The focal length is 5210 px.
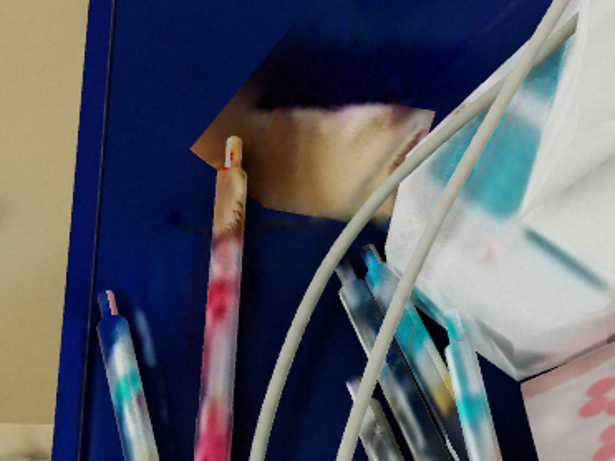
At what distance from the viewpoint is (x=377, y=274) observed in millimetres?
1655

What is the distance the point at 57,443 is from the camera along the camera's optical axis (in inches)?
64.58

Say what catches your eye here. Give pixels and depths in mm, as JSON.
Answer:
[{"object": "pink pen", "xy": [217, 314], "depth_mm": 1652}]

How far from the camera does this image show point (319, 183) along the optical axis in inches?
66.68

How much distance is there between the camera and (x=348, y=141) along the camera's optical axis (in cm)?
170.3

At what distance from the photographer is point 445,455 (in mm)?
1609

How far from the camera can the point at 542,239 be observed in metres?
1.644

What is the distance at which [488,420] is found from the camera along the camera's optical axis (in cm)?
159.8

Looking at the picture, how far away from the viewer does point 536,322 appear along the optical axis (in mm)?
1624

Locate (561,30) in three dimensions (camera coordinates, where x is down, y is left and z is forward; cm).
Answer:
(-6.4, -8.2, 168.2)
